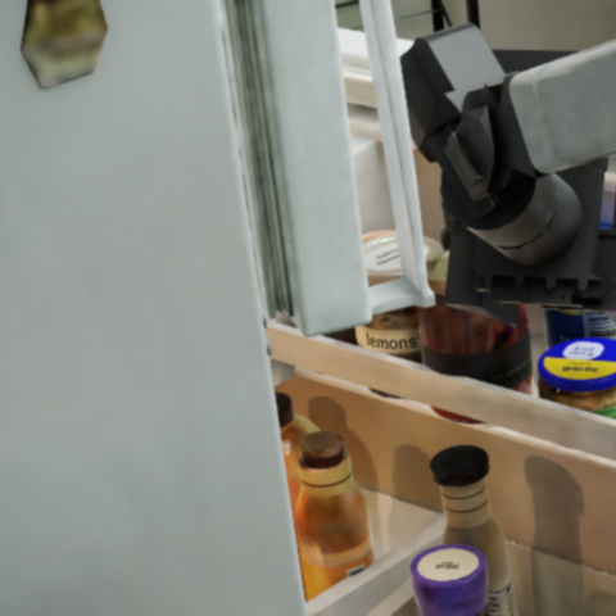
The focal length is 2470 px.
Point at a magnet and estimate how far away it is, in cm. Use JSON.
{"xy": [63, 26], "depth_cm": 121.5}
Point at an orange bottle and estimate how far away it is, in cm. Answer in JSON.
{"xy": [320, 498], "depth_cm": 182.4}
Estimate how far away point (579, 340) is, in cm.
163.3
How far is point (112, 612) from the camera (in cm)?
135.4
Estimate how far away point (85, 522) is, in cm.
132.7
